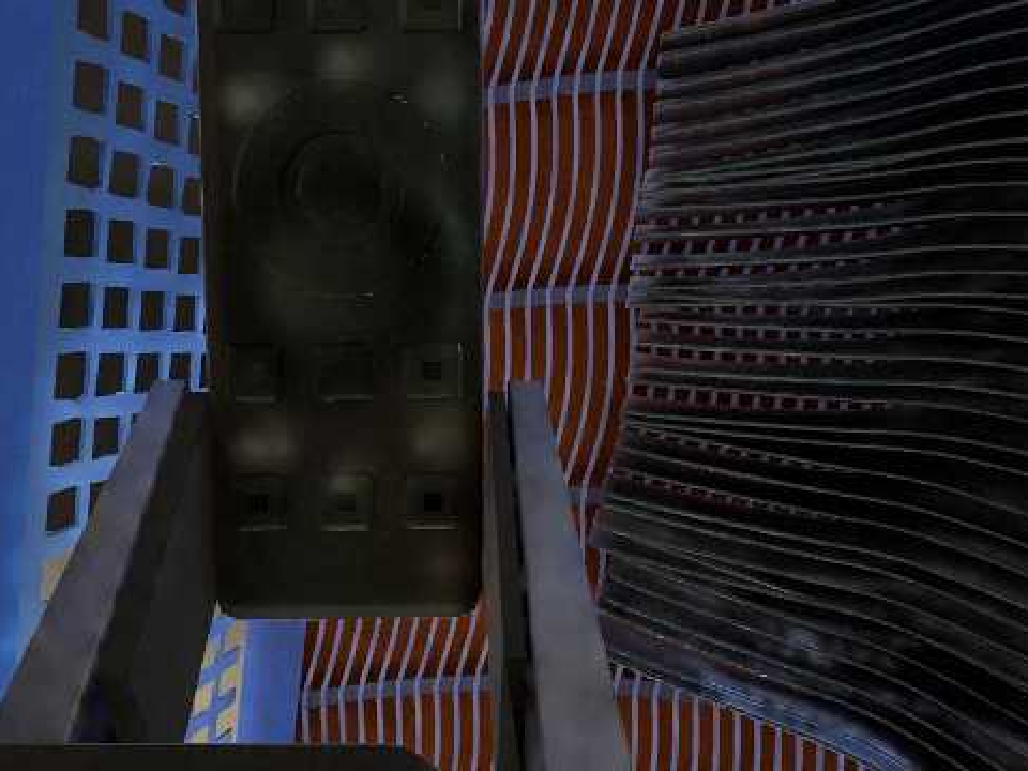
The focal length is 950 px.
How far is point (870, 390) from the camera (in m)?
0.241
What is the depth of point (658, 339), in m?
0.248
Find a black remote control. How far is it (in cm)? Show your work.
Pixel: (292, 283)
Edges: (205, 310), (483, 310)
Span in the image = 483 − 205 = 278 px
True span ≈ 3.3 cm
Distance from the camera = focal length × true span ÷ span in the image = 950 × 3.3 ÷ 278 = 11.3 cm
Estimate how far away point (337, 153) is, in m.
0.110
